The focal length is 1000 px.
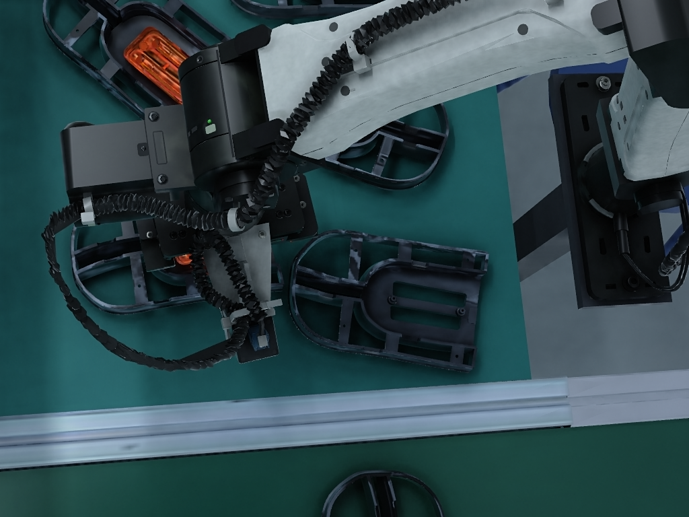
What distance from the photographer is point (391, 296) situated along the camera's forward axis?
0.816 m

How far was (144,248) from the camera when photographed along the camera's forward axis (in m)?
0.708

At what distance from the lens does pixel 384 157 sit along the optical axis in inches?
32.44

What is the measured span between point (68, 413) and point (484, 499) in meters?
0.338

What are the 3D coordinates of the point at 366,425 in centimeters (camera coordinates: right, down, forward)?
(1.8, 13.4, 80.2)

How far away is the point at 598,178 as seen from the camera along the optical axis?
2.682 ft

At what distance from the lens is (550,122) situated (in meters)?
1.834

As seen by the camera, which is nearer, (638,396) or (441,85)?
(441,85)

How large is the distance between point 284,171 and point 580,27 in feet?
0.595

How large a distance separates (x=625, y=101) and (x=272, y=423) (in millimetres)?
367

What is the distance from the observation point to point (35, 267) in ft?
2.598

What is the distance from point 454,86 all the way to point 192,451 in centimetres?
41.1

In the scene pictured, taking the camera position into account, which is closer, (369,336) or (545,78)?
(369,336)

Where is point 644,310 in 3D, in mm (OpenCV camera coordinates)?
(535, 93, 1778)

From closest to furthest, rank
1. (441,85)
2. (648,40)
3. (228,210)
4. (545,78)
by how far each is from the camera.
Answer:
(648,40), (441,85), (228,210), (545,78)

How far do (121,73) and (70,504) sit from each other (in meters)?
0.346

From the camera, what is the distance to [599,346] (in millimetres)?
1751

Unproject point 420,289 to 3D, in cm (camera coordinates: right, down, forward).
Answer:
(6.3, 2.6, 83.3)

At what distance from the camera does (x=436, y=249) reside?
82.3 cm

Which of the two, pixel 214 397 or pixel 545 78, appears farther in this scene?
pixel 545 78

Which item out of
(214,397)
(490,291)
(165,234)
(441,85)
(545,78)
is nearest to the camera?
(441,85)

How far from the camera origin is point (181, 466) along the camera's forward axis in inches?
30.77

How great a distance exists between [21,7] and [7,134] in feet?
0.374
